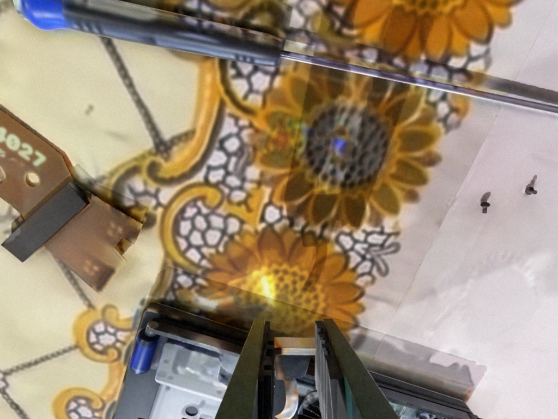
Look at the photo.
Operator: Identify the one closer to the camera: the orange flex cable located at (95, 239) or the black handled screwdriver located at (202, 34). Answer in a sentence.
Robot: The nearer one is the black handled screwdriver.
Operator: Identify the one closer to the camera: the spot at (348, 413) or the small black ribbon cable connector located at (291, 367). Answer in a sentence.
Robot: The nearer one is the spot at (348, 413).
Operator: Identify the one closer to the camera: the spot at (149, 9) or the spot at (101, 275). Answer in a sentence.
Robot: The nearer one is the spot at (149, 9).
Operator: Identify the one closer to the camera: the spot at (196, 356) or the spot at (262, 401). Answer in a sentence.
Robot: The nearer one is the spot at (262, 401).
